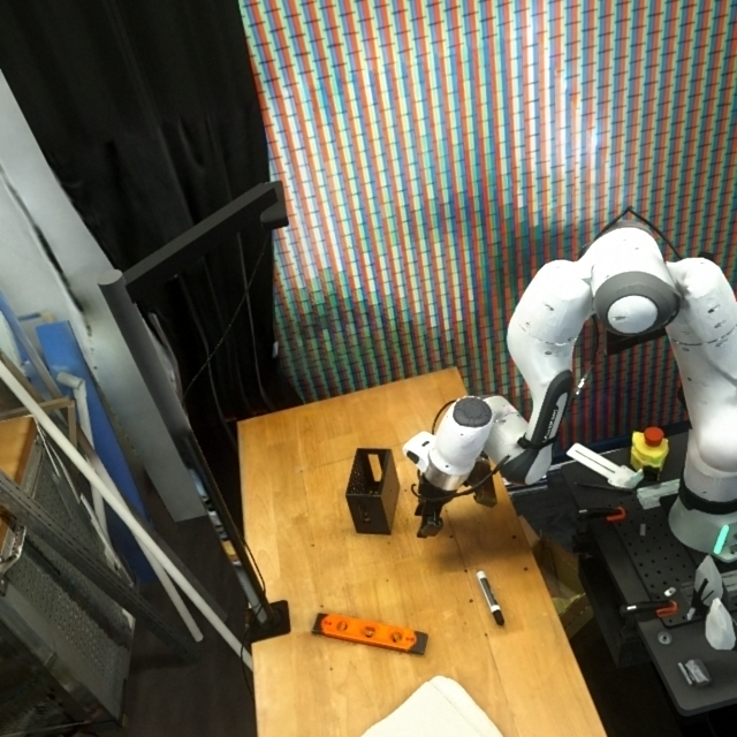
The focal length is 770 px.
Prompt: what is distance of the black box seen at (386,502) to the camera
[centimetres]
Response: 164

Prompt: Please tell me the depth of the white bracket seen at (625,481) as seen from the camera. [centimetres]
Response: 167

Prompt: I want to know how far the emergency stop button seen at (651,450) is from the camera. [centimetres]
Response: 167

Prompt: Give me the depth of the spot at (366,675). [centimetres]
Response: 146

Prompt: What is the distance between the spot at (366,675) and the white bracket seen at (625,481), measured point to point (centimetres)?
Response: 68

